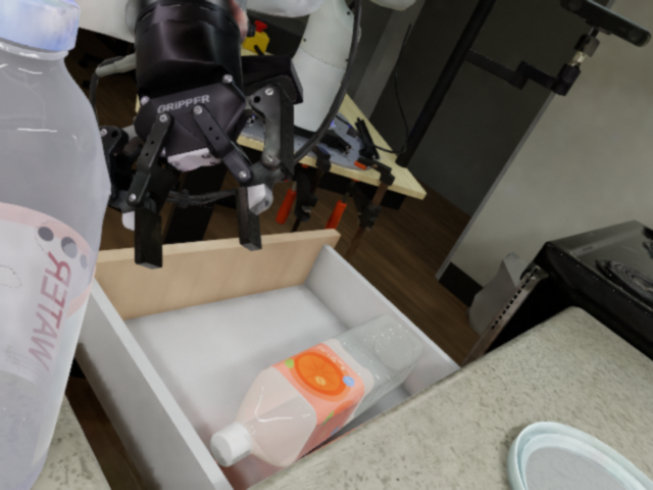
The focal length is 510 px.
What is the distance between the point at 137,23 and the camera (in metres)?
0.353

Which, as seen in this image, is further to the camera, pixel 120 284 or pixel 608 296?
pixel 608 296

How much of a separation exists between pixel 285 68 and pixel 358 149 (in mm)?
819

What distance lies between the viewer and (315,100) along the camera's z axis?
1.073 metres

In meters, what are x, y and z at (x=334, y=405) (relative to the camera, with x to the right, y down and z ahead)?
(0.008, 0.158, 0.503)

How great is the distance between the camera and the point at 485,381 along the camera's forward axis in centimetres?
56.0

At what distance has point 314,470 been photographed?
0.371 metres

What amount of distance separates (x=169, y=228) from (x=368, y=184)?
45.7 centimetres

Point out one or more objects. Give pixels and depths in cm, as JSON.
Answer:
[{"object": "clear plastic bottle", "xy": [308, 388], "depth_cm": 50.1}]

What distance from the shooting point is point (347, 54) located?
1046 mm

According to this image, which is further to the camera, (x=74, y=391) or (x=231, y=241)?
(x=74, y=391)

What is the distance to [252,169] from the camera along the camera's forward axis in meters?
0.328

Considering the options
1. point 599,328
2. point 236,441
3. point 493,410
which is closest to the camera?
point 236,441

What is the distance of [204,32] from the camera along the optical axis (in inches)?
13.37

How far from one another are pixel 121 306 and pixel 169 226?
583 millimetres

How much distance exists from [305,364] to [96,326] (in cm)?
20.8

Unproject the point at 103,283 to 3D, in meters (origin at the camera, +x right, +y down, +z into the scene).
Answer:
(-0.233, 0.040, 0.534)

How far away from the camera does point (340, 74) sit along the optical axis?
1069mm
